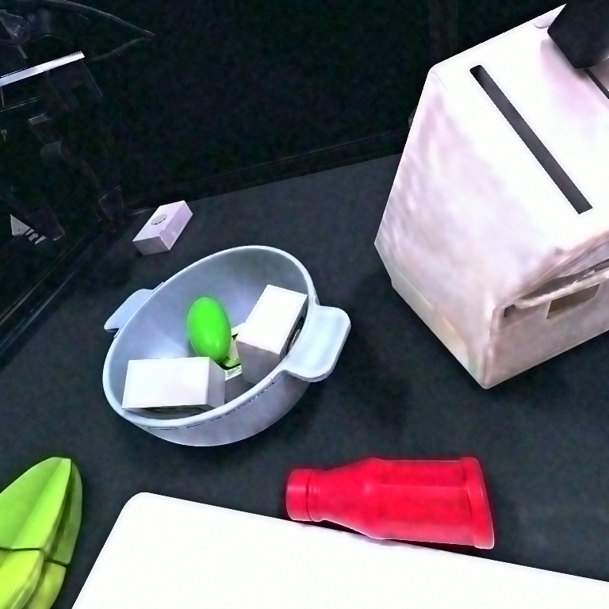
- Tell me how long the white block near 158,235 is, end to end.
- Approx. 8cm.
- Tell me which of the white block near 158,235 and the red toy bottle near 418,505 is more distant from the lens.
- The white block.
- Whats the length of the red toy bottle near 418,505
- Approx. 7cm.
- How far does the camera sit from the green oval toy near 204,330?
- Approx. 19cm.
